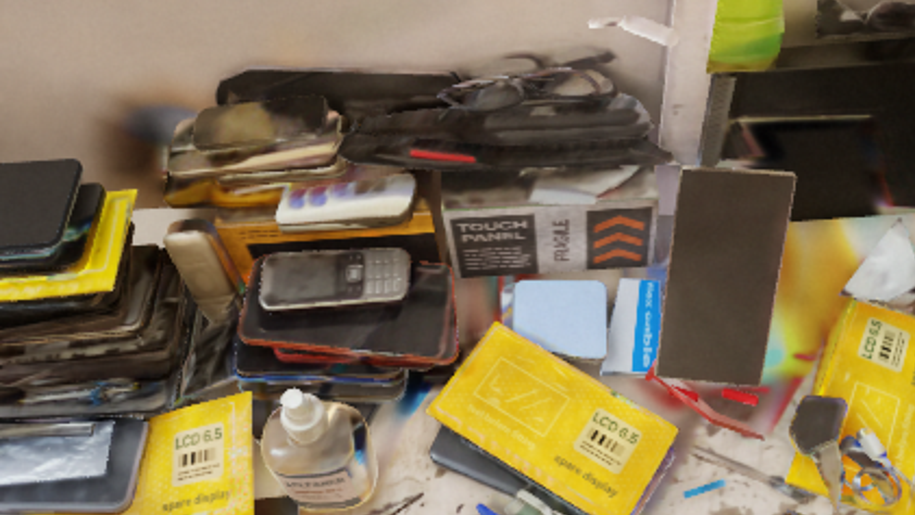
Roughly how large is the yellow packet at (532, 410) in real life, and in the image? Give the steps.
Real span ≈ 16.2 cm
Edges: (460, 367), (649, 480)
Span in pixels = √((649 - 460)² + (480 - 367)²) = 220 px
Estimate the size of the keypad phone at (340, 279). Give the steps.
Real span ≈ 11.0 cm
Edges: (261, 284), (410, 276)
Span in pixels = √((410 - 261)² + (284 - 276)²) = 149 px
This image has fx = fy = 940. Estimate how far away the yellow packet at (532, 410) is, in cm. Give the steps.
Distance from the camera = focal length · real span / span in pixels = 940 · 16.2 / 220 = 69.2 cm
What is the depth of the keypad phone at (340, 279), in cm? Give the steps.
Distance from the camera = focal length · real span / span in pixels = 940 · 11.0 / 149 = 69.4 cm
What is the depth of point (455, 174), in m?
0.73
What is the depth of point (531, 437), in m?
0.67
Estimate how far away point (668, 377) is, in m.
0.67
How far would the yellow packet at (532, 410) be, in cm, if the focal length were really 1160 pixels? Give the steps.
Distance from the camera = focal length · real span / span in pixels = 1160 · 16.2 / 220 = 85.4 cm
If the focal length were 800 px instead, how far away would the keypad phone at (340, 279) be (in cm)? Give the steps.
Distance from the camera = focal length · real span / span in pixels = 800 · 11.0 / 149 = 59.1 cm
